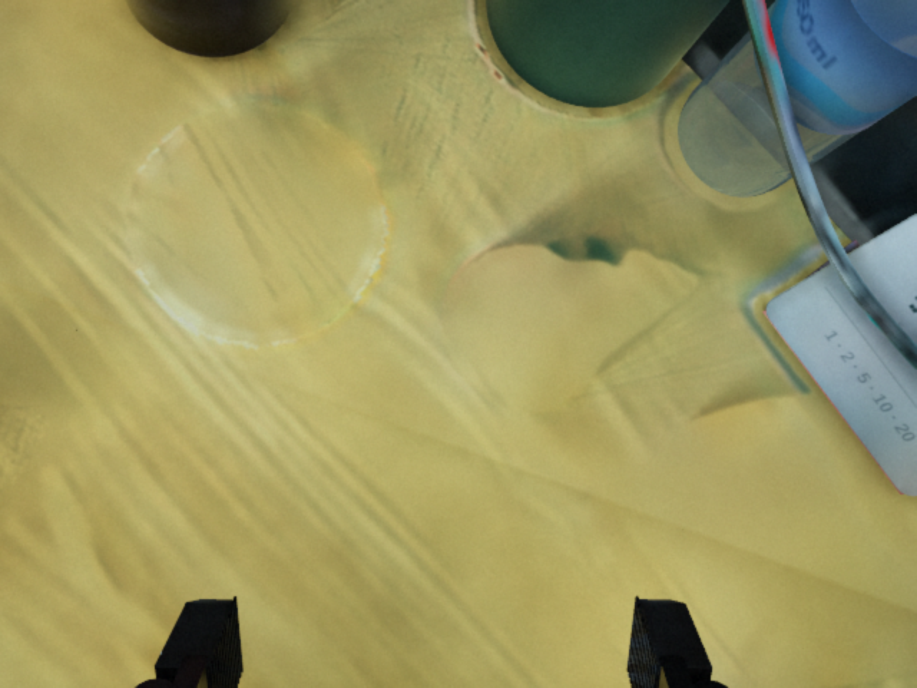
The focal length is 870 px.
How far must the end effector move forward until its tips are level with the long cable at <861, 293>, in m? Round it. Estimated 0.21 metres.
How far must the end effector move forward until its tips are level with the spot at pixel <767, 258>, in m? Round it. Estimated 0.26 metres.
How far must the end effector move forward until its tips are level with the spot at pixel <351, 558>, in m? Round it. Estimated 0.17 metres.
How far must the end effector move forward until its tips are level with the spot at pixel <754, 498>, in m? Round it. Estimated 0.20 metres.
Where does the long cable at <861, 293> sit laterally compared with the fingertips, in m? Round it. Just about 0.17 metres to the right.
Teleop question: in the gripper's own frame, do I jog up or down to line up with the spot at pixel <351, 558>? In gripper coordinates, pointing straight at the spot at pixel <351, 558> requires the gripper to move down.
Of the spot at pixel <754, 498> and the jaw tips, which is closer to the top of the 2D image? The spot at pixel <754, 498> is nearer the top of the 2D image than the jaw tips.
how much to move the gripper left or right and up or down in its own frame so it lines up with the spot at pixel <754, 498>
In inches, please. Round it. Move the gripper 5 inches to the right and 4 inches down.
